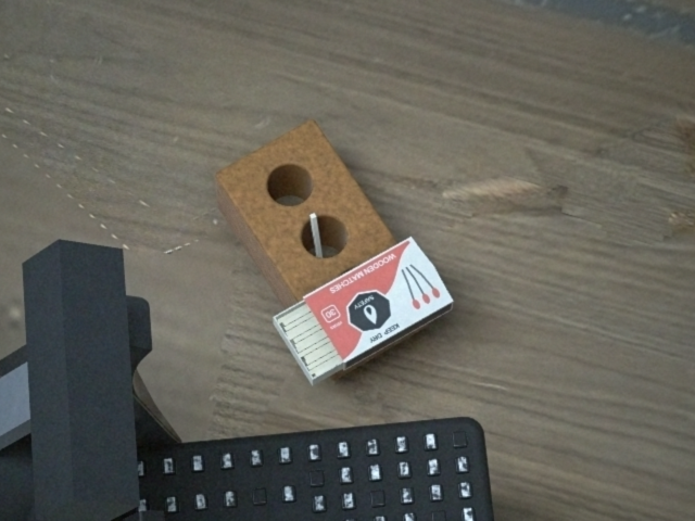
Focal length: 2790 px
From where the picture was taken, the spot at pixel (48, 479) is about 3.0 ft away.
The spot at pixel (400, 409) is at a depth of 4.1 ft.
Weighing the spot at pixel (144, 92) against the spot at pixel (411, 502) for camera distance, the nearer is the spot at pixel (411, 502).
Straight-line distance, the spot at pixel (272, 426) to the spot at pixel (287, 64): 0.6 ft.
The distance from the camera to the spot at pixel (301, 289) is 4.0 ft.
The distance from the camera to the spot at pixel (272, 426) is 4.1 ft.
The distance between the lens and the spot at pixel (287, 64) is 4.3 ft.
